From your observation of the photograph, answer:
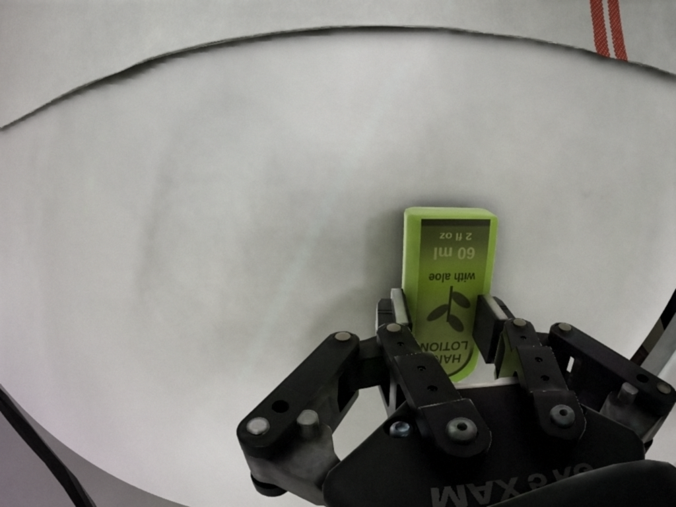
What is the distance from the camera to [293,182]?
0.542 ft

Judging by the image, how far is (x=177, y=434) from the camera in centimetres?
23.6

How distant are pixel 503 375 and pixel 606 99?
0.16 m

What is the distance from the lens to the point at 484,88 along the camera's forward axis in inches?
5.61

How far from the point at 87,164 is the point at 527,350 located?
0.25 meters

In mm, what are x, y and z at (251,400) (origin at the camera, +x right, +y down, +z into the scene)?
(-59, 101, 213)

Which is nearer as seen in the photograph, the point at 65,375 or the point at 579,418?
the point at 579,418

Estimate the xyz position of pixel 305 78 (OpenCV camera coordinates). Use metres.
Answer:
(-0.016, -0.085, 0.149)

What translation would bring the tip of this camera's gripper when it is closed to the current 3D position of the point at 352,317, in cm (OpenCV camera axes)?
(-4.1, 1.0, 2.3)

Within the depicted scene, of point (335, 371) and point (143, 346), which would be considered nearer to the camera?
point (335, 371)

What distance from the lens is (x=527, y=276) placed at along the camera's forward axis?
6.71 inches

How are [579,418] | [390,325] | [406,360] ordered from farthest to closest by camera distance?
[390,325] > [406,360] > [579,418]

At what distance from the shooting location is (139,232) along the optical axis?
0.594 feet

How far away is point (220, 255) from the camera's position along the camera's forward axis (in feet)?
0.59

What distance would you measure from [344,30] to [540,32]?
0.331 ft

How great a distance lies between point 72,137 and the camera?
16.5 centimetres

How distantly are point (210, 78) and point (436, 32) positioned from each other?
0.381ft

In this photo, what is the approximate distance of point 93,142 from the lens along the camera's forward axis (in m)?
0.17

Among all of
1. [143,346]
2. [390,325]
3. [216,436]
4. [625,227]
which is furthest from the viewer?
[216,436]

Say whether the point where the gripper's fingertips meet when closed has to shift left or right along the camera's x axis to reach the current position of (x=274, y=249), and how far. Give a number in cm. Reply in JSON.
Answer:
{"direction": "left", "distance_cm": 8.2}

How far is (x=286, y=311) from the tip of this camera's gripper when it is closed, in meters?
0.08

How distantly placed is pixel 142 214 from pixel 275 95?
104 millimetres

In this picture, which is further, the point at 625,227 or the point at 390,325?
the point at 625,227

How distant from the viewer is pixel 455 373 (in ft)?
0.52

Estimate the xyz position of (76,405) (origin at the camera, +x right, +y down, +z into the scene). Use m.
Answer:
(-0.265, 0.154, 0.247)

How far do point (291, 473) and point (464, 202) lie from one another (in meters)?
0.14

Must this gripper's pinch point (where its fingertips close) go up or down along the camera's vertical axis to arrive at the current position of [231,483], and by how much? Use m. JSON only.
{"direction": "down", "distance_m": 0.188}
